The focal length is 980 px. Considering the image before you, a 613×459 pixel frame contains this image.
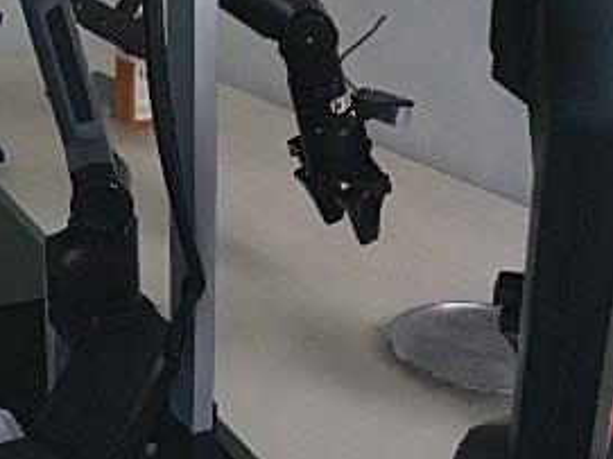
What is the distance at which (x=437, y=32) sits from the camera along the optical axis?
1631 mm

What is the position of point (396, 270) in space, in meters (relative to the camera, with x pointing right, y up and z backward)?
(0.112, -0.051, -1.247)

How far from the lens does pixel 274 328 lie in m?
1.066

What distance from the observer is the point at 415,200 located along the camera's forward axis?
152.3 cm

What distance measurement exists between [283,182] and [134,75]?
43.9 centimetres

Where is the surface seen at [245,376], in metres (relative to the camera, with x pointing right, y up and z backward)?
(-0.061, -0.144, -0.962)

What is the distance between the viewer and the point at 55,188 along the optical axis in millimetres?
1488

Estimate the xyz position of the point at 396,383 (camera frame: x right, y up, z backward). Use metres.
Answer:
(0.087, -0.150, -0.969)

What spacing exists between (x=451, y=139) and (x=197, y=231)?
1037 mm

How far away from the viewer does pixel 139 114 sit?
1859 mm

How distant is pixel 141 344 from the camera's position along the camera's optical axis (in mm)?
962

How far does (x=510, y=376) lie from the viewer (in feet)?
3.265

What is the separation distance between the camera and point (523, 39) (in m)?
0.383

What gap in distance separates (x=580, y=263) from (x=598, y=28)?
0.295ft

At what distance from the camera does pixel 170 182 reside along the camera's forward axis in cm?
62.6
